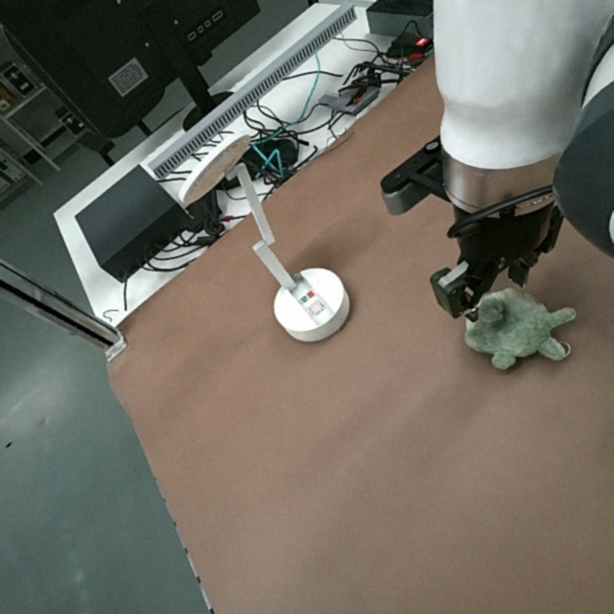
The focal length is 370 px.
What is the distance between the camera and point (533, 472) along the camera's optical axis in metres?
0.405

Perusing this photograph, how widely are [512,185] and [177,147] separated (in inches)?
40.32

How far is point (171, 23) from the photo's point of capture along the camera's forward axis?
1000 mm

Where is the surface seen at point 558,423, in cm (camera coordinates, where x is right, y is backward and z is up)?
(28.3, -42.0, -13.1)

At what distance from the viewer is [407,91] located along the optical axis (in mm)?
837

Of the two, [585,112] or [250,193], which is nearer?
[585,112]

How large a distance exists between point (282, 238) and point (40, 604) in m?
1.603

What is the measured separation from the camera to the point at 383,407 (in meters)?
0.500

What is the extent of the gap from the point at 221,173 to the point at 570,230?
0.495 m

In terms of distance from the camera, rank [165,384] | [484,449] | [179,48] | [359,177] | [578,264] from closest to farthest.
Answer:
[484,449] < [578,264] < [165,384] < [359,177] < [179,48]

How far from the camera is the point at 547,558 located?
366 mm

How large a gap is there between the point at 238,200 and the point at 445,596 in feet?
2.633

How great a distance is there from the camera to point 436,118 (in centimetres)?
76.2

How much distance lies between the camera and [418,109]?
0.797 meters

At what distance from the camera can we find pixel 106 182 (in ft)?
3.932

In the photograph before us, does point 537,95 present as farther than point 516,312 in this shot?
No

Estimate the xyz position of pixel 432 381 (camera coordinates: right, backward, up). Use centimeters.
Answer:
(16.6, -49.4, -9.8)
